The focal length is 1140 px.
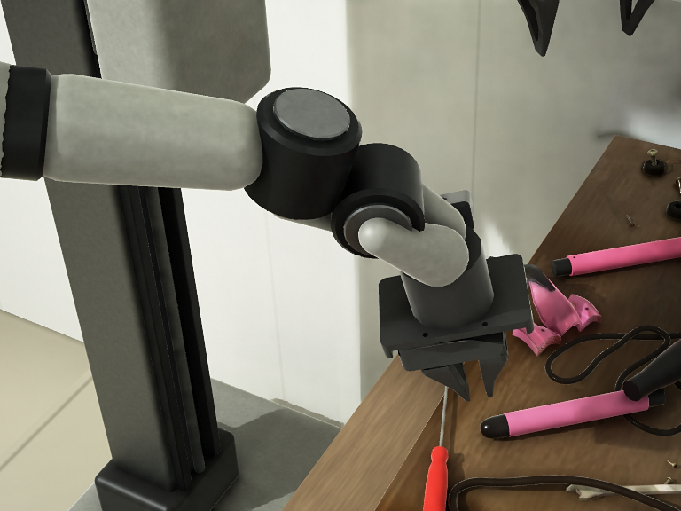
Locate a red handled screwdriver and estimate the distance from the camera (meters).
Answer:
(434, 493), 0.852 meters

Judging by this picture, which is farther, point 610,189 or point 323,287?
point 323,287

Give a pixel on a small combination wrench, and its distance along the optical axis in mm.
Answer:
(667, 488), 861 mm

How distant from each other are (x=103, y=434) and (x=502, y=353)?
1.311 metres

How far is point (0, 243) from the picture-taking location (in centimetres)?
207.9

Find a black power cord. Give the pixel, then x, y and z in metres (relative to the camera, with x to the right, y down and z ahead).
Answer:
(521, 482), at (0.137, 0.171, 0.860)

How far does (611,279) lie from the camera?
3.483ft

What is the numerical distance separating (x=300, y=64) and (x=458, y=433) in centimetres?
69.4

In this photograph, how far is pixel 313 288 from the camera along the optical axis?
1.714m

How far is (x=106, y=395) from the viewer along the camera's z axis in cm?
142.4

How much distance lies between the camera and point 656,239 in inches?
43.49

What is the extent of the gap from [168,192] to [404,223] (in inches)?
24.39

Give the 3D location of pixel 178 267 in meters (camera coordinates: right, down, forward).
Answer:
(-0.189, 0.014, 1.330)

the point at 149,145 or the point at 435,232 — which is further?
the point at 435,232

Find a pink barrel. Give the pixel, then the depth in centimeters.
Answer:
[605, 259], 105.8 centimeters

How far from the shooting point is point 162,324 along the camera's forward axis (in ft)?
4.319

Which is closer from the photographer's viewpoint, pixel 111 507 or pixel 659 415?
pixel 659 415

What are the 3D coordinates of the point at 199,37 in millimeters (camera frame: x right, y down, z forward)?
(-126, -194, 1014)

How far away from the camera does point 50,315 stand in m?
2.135

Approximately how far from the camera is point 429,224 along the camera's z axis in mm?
719

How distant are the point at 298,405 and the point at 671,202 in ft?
3.011
